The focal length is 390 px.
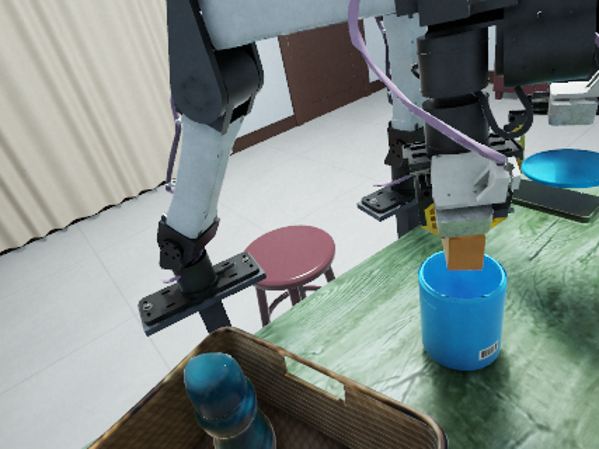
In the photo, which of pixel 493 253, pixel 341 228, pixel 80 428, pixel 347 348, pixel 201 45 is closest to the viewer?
pixel 201 45

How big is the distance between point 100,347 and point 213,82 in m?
1.714

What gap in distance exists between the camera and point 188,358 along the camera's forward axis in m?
0.412

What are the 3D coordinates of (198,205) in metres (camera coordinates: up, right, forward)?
(0.025, -0.136, 0.540)

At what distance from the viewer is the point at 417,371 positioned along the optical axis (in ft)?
1.574

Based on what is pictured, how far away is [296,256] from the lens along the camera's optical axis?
1254 millimetres

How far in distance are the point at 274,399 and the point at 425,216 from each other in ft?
0.889

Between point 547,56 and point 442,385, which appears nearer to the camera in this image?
point 547,56

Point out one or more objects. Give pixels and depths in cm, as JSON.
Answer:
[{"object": "blue canister", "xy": [469, 317], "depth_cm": 41.6}]

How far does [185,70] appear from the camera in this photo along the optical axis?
15.73 inches

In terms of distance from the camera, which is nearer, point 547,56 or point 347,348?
point 547,56

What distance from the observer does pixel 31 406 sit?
1.563m

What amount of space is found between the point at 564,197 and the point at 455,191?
1.721ft

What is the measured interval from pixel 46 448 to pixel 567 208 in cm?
170.6

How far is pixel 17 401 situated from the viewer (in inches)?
62.84

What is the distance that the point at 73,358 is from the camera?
173.7cm

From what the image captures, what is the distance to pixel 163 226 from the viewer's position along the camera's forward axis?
57.9 centimetres

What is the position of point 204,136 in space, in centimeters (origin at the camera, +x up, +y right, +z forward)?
(10.1, -10.9, 46.0)
